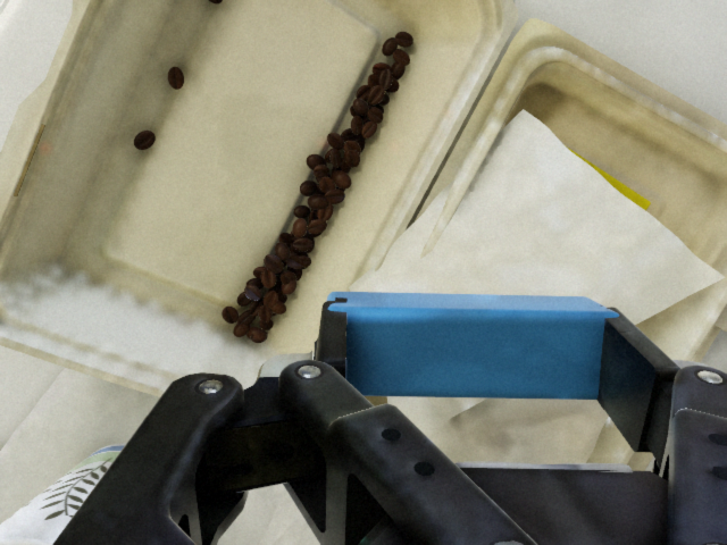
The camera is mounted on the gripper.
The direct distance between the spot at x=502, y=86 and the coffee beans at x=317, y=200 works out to 11 cm.
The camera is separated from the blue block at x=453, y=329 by 15 cm.
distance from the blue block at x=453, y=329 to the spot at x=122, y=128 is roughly 20 cm
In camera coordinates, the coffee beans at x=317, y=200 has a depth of 30 cm.
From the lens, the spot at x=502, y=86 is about 28 cm away.
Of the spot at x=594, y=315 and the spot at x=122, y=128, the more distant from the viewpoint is the spot at x=122, y=128.
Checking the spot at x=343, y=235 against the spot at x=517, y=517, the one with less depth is the spot at x=517, y=517.
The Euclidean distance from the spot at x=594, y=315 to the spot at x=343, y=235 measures 17 cm.
